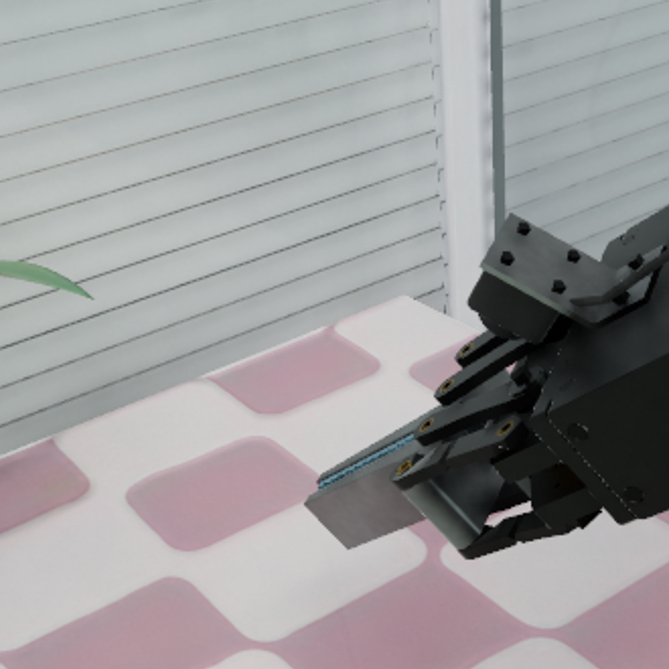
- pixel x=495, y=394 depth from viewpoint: 0.360 m
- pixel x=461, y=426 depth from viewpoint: 0.368 m
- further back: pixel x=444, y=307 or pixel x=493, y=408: pixel x=444, y=307
